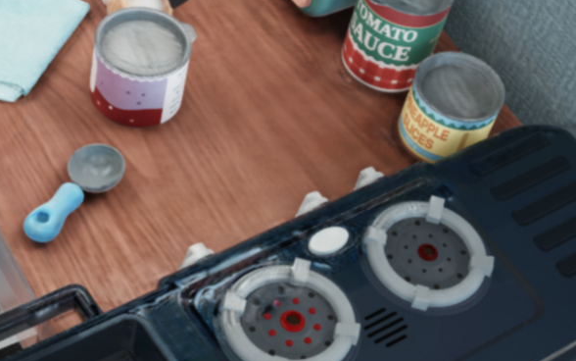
Input: Which sits further from the lens, the dark blue toy stove located at (440,360) or the spot at (434,72)?
Output: the spot at (434,72)
Input: Which sits further from the lens, the white stove button located at (328,244) or the spot at (484,22)?
Output: the spot at (484,22)
Input: Which sits further from the lens, the spot at (437,346) or the spot at (347,18)?
Output: the spot at (347,18)
